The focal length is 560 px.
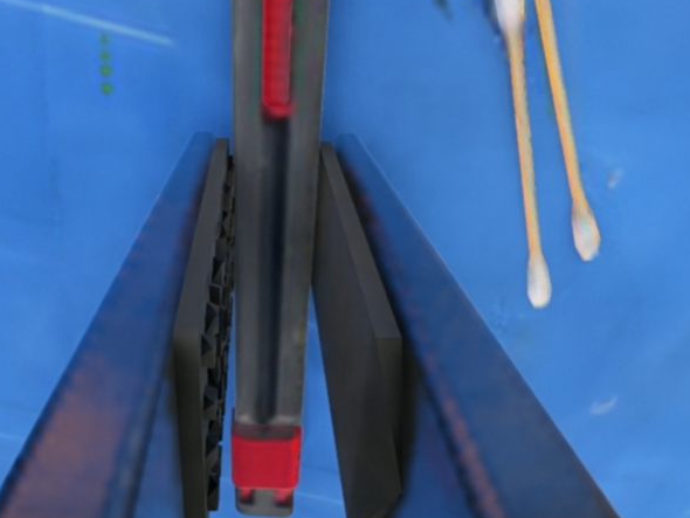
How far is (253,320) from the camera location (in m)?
0.095

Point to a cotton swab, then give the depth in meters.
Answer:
(513, 1), 0.096 meters

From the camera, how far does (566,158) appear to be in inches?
4.51

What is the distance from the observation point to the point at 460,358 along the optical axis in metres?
0.042

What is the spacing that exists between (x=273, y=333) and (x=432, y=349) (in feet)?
0.189

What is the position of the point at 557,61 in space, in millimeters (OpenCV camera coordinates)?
(37, -36, 105)

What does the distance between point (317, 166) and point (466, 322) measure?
0.044 m

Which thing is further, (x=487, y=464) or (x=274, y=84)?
(x=274, y=84)

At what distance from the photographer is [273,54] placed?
0.071 meters

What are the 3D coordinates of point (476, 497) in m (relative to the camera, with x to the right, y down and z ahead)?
(0.007, 0.013, 0.033)

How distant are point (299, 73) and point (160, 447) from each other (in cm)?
5.4

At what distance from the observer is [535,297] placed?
0.129 meters

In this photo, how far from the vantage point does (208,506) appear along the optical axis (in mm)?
54

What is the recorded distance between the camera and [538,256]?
12.4 centimetres

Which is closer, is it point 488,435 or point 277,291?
point 488,435

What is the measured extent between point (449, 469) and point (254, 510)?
0.096m

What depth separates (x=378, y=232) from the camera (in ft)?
0.192

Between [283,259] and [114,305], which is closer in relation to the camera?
[114,305]
